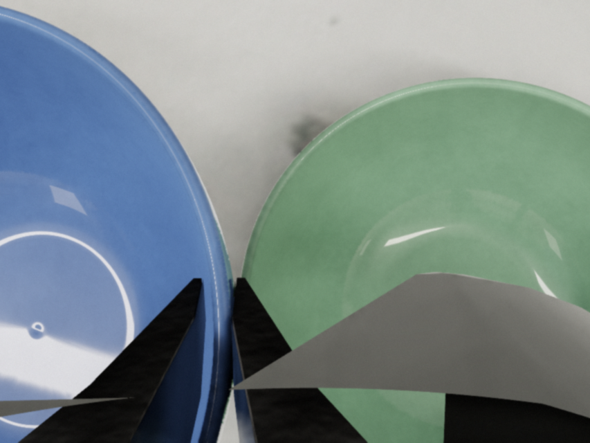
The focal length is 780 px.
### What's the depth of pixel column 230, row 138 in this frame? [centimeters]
30 cm

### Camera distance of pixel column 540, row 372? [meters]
0.02 m

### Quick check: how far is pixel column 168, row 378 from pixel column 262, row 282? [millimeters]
120 mm

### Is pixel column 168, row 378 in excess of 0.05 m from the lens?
Yes

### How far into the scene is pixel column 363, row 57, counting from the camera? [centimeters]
29 cm

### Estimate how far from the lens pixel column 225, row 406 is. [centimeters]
13 cm

